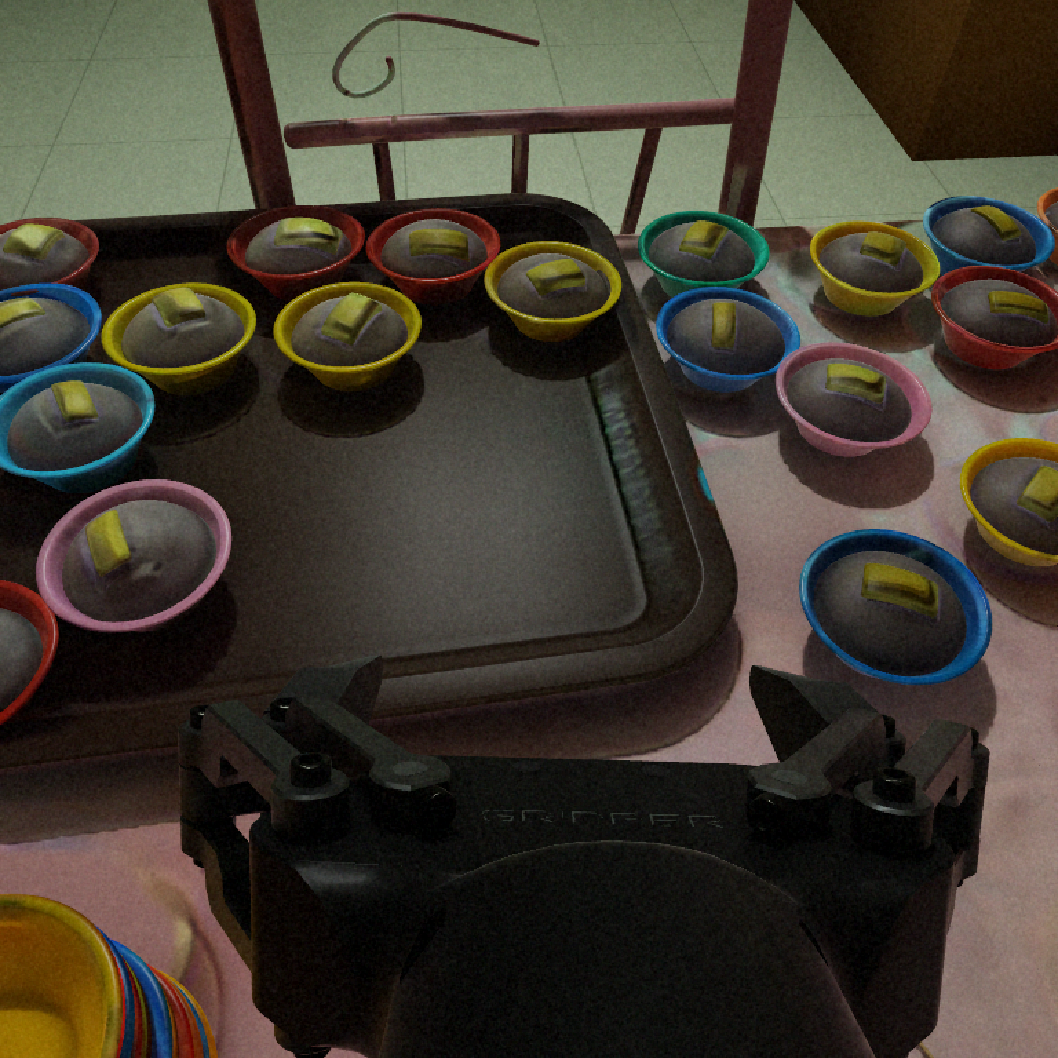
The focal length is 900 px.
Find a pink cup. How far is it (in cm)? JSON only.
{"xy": [179, 554], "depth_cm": 36.9}
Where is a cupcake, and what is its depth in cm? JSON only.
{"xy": [875, 586], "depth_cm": 36.7}
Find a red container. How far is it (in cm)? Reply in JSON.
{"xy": [1010, 325], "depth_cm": 48.5}
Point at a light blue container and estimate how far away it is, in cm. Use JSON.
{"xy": [42, 441], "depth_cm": 40.7}
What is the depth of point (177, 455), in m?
0.45
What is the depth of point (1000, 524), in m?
0.41
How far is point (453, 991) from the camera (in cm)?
7.7
